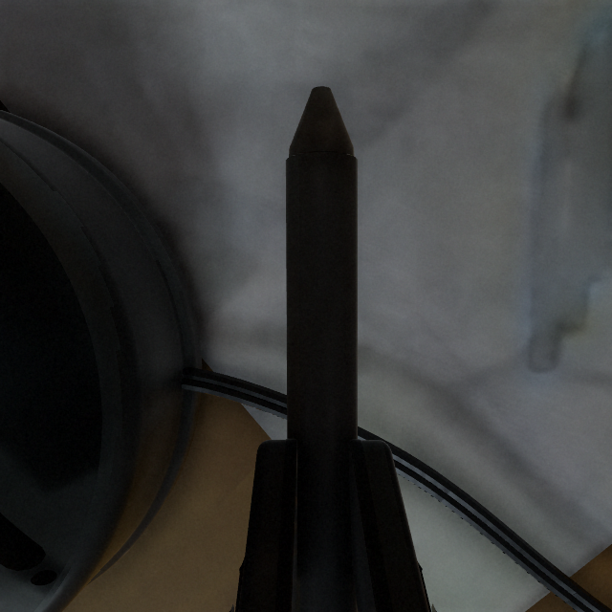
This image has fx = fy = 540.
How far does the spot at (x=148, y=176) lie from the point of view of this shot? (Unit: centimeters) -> 17.5 centimetres
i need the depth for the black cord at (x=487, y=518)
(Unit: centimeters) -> 16.2 centimetres
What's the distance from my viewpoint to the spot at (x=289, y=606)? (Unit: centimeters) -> 6.4 centimetres
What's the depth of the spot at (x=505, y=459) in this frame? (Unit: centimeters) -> 18.0 centimetres
